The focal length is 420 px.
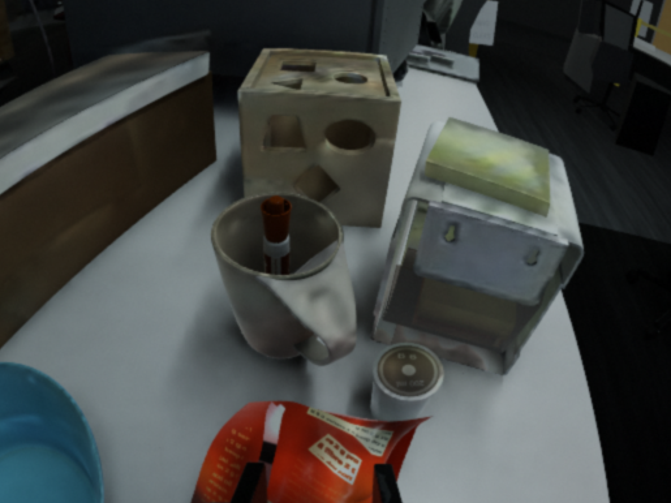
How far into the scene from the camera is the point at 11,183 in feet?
0.832

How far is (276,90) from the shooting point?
1.113 ft

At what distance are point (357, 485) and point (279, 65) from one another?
386mm

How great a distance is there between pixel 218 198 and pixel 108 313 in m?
0.184

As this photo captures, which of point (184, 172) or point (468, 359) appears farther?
point (184, 172)

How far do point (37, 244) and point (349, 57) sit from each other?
370mm

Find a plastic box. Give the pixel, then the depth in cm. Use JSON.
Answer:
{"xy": [517, 278], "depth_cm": 24.0}

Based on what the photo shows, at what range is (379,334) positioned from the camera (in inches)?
13.03

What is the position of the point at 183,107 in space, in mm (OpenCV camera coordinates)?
(-165, -157, 418)

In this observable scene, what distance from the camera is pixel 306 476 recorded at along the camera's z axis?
0.550 feet

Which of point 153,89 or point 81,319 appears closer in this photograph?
point 81,319

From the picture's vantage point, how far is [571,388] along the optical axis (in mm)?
300

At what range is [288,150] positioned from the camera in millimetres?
377

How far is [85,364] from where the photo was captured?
0.936 ft

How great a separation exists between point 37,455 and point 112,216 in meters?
0.238

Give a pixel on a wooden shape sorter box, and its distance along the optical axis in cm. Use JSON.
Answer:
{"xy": [300, 159], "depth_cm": 38.1}

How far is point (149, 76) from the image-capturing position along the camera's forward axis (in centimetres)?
36.3

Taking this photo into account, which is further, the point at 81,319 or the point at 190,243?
the point at 190,243

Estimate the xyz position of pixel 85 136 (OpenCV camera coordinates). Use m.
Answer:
(-0.215, -0.101, 0.310)
